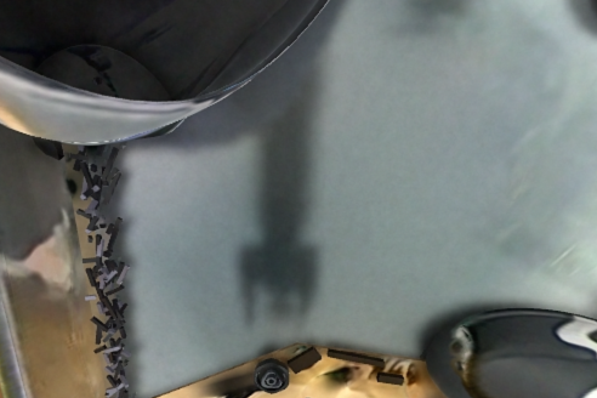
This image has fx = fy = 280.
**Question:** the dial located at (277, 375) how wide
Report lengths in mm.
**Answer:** 29 millimetres.

